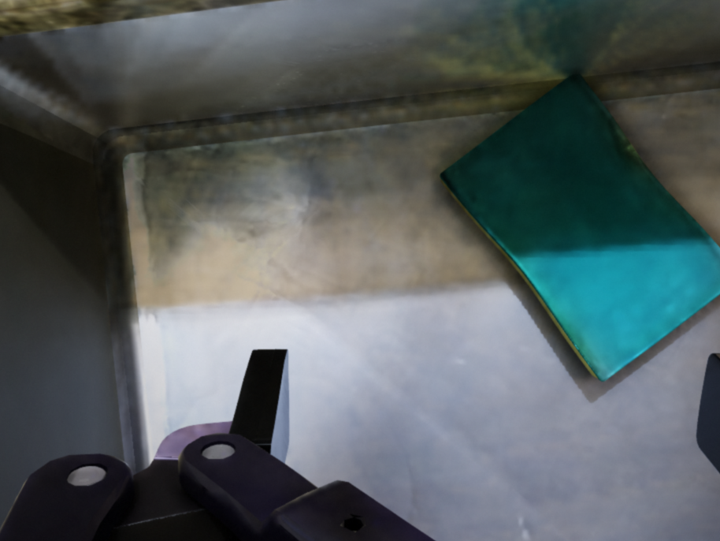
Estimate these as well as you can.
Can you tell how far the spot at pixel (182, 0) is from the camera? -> Around 208 mm.
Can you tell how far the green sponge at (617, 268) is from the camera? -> Around 322 mm.
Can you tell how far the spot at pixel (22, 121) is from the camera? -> Around 285 mm.
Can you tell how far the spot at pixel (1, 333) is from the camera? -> Around 259 mm.
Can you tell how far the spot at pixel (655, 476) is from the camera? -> Around 340 mm.
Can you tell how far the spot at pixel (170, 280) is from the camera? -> Around 350 mm.
